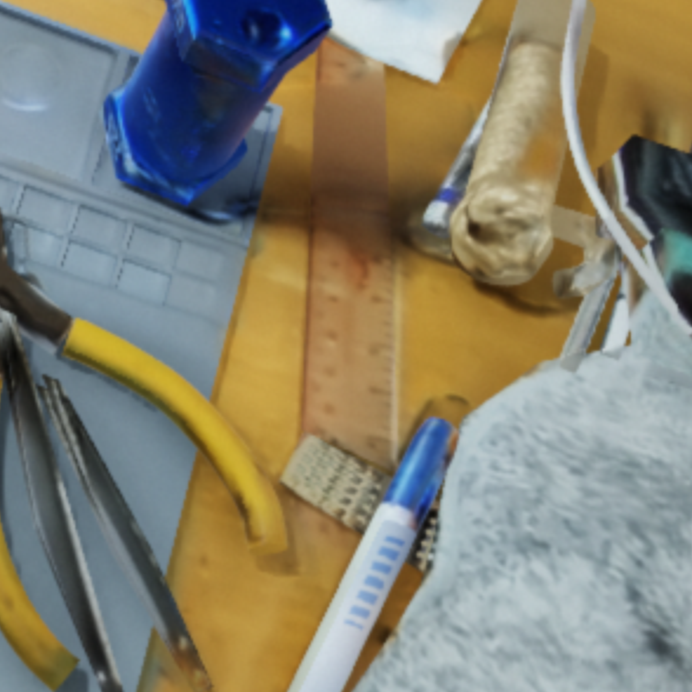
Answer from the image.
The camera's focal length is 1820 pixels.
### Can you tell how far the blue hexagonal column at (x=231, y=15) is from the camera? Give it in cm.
Close to 43 centimetres.

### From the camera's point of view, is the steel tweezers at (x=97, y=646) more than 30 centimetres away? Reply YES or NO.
YES

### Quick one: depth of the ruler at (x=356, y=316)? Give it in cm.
50 centimetres from the camera.

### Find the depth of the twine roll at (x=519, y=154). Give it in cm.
It's 51 centimetres away.

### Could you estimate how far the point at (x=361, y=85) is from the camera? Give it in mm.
530 millimetres from the camera.

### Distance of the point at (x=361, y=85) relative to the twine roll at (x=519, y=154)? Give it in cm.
Around 5 centimetres, point to point.

